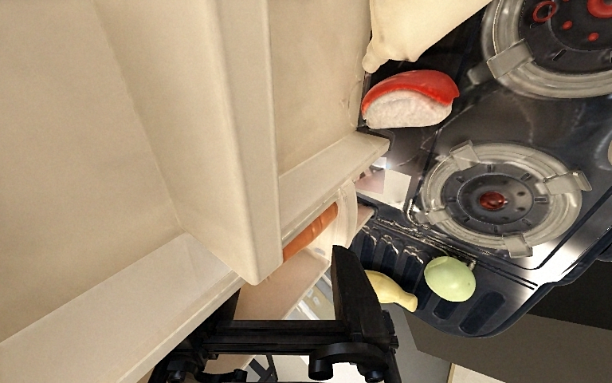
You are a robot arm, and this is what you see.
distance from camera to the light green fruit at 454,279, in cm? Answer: Estimated at 18.4 centimeters.
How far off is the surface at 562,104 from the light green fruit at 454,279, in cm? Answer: 12.9 centimeters or so.
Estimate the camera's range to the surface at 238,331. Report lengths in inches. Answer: Around 4.0 inches.
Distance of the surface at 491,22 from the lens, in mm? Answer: Close to 129 millimeters.
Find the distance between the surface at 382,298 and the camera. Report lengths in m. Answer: Roughly 0.245 meters.
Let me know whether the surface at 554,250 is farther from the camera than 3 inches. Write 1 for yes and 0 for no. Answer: 1
